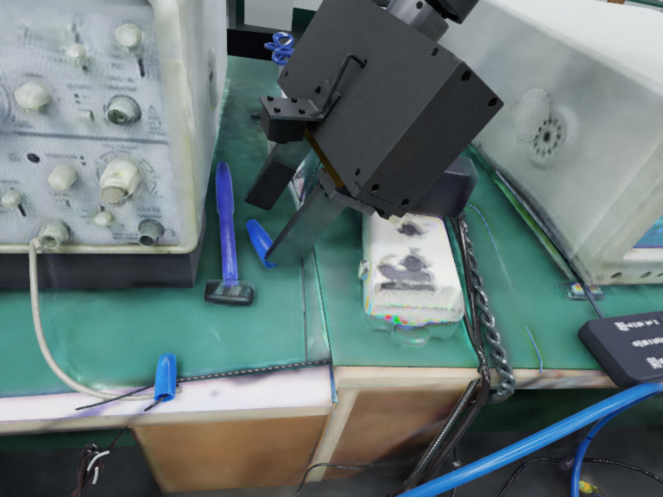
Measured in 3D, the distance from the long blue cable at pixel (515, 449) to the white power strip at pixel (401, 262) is 123 mm.
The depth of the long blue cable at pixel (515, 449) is 198 mm.
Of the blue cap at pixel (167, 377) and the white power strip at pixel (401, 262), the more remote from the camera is the white power strip.
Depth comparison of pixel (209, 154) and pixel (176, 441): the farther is pixel (209, 154).
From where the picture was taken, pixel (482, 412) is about 435 mm away.
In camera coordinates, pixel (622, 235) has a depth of 275 mm.
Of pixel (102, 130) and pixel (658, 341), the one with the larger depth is pixel (658, 341).
